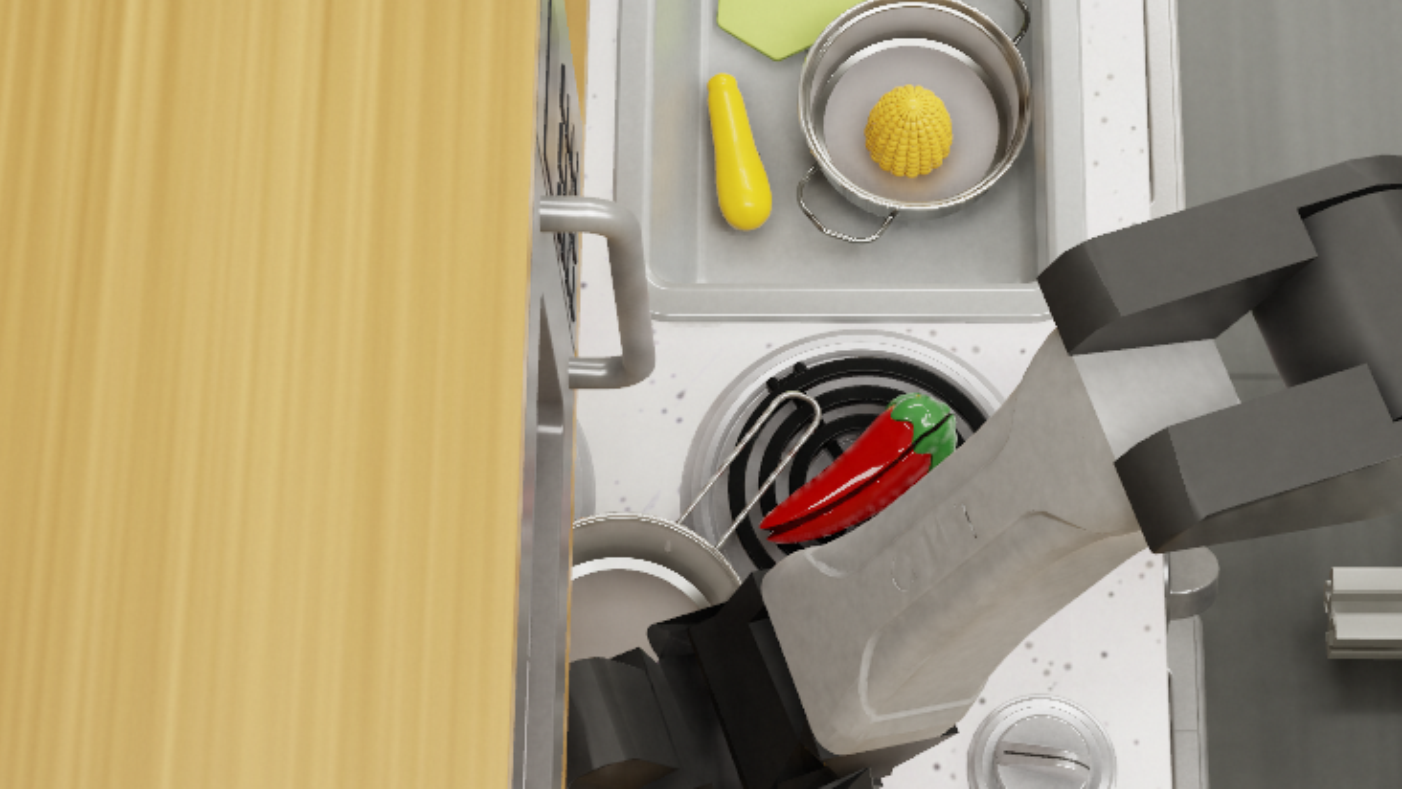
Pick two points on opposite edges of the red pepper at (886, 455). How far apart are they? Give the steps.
Physical size ≈ 8.2 cm
Endpoints: (782, 543), (947, 405)
Size in pixels = √((947 - 782)² + (543 - 405)²) = 215 px
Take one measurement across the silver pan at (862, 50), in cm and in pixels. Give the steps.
Physical size ≈ 9.7 cm
Endpoints: (796, 107), (1032, 107)
Size in pixels = 1032 - 796 = 236 px
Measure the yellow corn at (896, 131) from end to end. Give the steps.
Physical size ≈ 3.7 cm
Endpoints: (864, 131), (951, 131)
Size in pixels = 951 - 864 = 87 px
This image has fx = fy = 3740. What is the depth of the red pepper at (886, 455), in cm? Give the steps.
Depth = focal length × physical size / size in pixels = 3740 × 8.2 / 215 = 142.6 cm
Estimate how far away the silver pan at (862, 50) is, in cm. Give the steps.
Depth = focal length × physical size / size in pixels = 3740 × 9.7 / 236 = 153.7 cm
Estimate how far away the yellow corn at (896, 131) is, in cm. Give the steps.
Depth = focal length × physical size / size in pixels = 3740 × 3.7 / 87 = 159.1 cm
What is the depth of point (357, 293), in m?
0.97
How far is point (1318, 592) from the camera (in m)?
2.01
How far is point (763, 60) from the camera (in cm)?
158.8
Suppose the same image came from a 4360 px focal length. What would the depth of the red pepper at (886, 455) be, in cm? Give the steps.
Depth = focal length × physical size / size in pixels = 4360 × 8.2 / 215 = 166.3 cm
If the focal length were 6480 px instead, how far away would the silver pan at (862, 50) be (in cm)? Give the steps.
Depth = focal length × physical size / size in pixels = 6480 × 9.7 / 236 = 266.3 cm
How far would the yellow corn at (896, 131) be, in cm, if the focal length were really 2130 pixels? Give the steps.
Depth = focal length × physical size / size in pixels = 2130 × 3.7 / 87 = 90.6 cm
